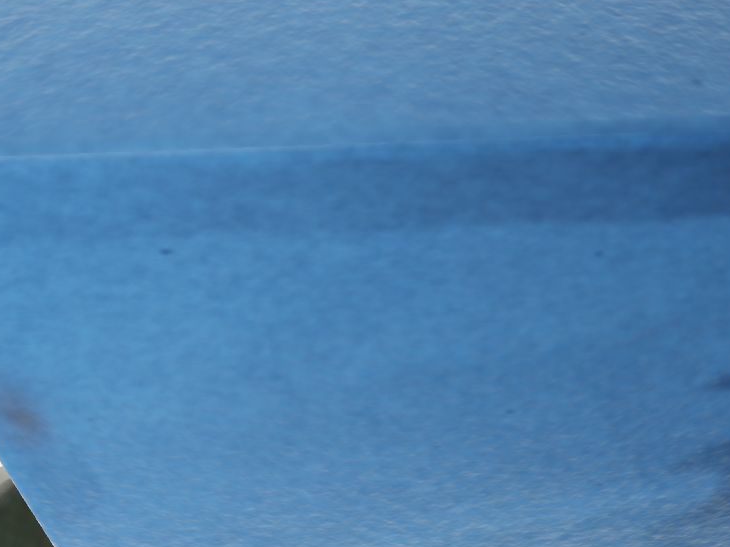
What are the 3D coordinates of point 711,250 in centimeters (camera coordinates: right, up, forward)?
(1.5, 0.1, 3.7)

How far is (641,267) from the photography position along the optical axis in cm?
3.7

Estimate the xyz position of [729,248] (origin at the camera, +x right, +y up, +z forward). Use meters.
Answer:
(0.016, 0.001, 0.037)

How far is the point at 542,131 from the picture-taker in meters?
0.03

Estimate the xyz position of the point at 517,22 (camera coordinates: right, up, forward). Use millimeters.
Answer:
(7, 11, 37)

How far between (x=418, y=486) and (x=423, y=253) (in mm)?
20

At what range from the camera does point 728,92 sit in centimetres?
3.3

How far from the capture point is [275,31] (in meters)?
0.04

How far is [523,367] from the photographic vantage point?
4.2 cm

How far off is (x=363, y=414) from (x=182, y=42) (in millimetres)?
20

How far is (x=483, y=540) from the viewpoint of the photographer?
56mm

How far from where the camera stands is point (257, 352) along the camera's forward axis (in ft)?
0.13

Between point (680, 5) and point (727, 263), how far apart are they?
12mm

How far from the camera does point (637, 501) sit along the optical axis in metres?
0.05

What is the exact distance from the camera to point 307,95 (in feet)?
0.11

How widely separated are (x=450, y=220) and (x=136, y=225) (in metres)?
0.01
